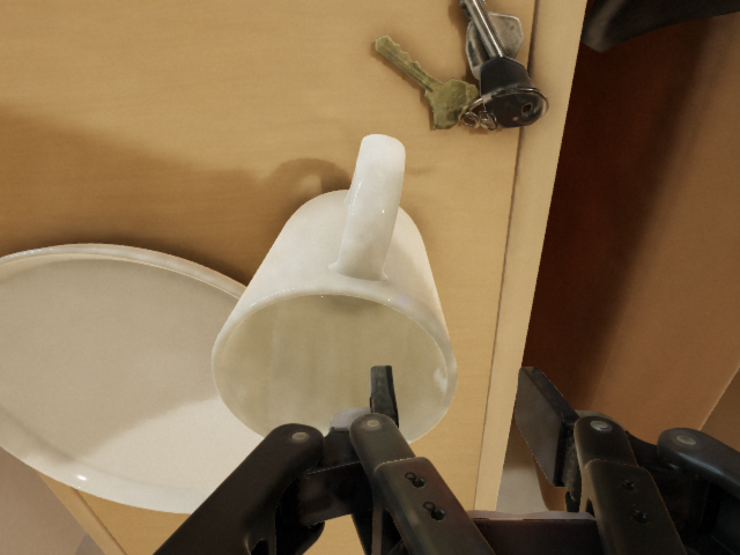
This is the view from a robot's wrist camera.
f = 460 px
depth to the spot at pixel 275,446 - 10.9 cm.
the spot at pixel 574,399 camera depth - 40.5 cm.
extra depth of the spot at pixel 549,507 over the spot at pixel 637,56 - 20.2 cm.
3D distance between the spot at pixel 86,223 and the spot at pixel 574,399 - 39.0 cm.
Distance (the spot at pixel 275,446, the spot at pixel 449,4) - 17.7 cm.
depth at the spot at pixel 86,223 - 25.3 cm.
